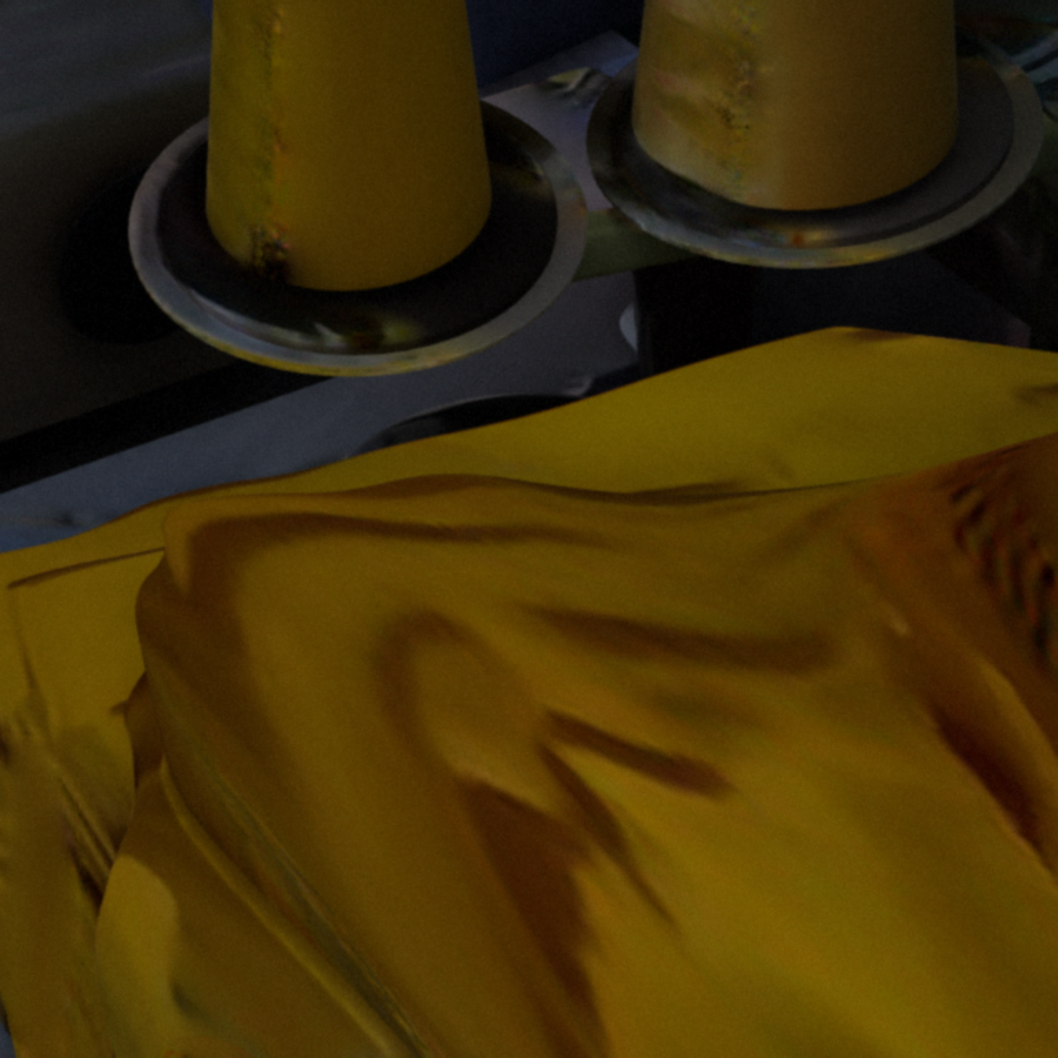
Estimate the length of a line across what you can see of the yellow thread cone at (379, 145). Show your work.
Physical size ≈ 7.0 cm
Endpoints: (208, 145), (484, 145)
Size in pixels = 484 − 208 = 276 px
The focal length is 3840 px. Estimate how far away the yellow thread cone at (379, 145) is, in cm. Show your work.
Depth = focal length × physical size ÷ size in pixels = 3840 × 7.0 ÷ 276 = 97.4 cm
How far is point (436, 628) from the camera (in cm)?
80.8
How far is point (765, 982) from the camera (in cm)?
74.9
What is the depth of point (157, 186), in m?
1.013
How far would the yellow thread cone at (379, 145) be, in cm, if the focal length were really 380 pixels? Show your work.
Depth = focal length × physical size ÷ size in pixels = 380 × 7.0 ÷ 276 = 9.6 cm
